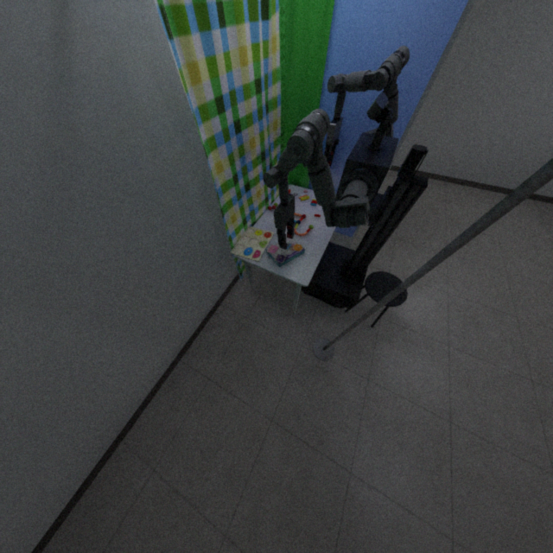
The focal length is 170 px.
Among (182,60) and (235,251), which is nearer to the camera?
(182,60)

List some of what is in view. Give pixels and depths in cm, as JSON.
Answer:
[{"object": "checkered cloth", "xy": [159, 8], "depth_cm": 44.2}, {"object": "wooden shape puzzle board", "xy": [248, 236], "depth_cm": 130.9}]

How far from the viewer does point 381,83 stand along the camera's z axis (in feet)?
2.670

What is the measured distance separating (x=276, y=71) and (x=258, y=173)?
51.3cm

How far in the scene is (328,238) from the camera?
1.294 m

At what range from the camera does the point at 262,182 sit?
49.65 inches

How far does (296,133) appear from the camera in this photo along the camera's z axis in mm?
467

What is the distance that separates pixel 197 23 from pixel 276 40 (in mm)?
581

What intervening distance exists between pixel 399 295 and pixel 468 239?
1148 mm

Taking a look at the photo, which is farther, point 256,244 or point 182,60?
point 256,244

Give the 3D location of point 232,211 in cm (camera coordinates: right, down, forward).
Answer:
(-28.3, -42.3, 111.4)

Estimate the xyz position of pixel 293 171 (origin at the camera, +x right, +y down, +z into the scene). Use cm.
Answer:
(15.6, -97.3, 159.2)

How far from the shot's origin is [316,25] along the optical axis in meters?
0.933

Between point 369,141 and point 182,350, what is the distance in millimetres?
1961

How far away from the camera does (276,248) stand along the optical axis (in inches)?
47.17

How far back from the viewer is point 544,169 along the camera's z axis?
10.00 inches

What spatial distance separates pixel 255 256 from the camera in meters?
1.205

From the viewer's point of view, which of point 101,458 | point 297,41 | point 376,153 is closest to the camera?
point 376,153
